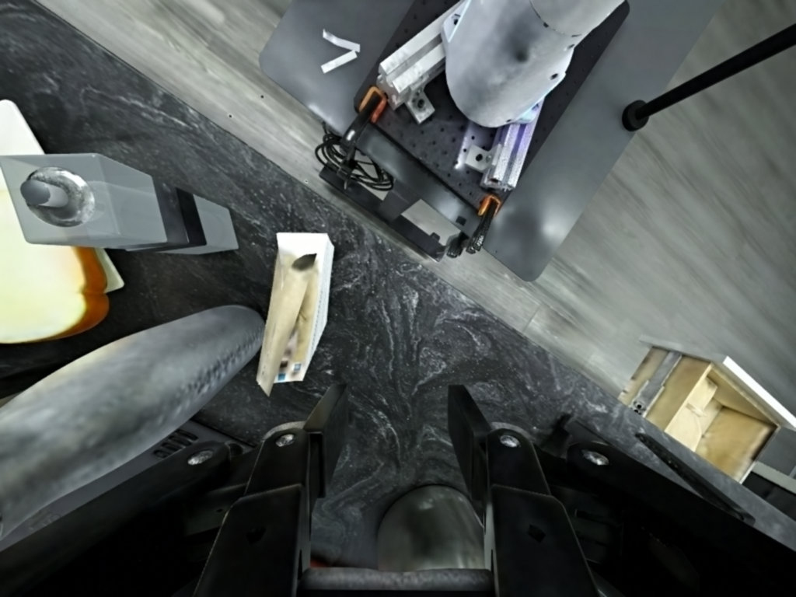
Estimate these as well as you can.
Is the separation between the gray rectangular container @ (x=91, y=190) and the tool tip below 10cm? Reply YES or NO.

NO

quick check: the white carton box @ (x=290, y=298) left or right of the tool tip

Left

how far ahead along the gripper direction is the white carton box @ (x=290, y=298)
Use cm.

3.8cm

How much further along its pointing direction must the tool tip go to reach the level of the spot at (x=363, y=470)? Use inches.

9.3in

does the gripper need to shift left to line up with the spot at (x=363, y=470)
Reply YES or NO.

YES

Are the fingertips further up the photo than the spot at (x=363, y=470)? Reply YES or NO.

YES

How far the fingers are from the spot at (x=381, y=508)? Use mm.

381mm

